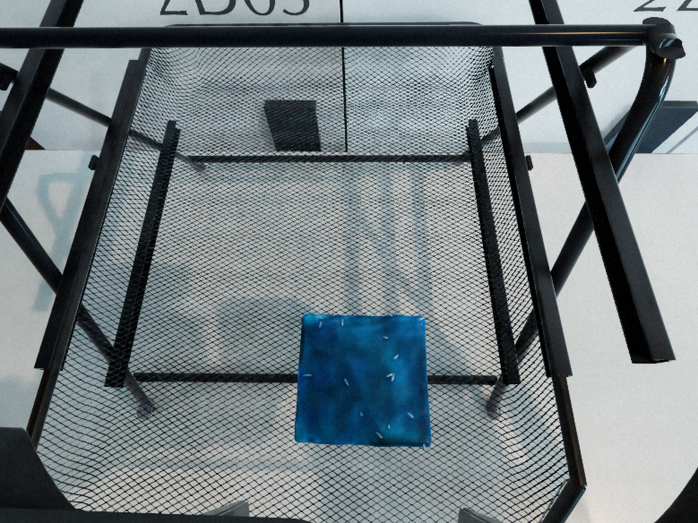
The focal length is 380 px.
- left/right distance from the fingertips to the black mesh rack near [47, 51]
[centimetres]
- left: 16.8 centimetres
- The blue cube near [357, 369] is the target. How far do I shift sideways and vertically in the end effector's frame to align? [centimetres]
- right: 0.1 centimetres, up: 3.0 centimetres
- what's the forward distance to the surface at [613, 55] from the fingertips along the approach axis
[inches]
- 3.1 inches
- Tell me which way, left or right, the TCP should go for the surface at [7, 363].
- left
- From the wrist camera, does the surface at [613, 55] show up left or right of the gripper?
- right
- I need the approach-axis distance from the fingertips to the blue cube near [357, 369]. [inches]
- 1.8 inches
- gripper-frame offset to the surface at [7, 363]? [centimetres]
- left: 31.1 centimetres, down: 6.2 centimetres, forward: 19.1 centimetres
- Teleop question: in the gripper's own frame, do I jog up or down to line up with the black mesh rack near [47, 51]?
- up
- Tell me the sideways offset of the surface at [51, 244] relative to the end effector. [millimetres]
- left: 309 millimetres
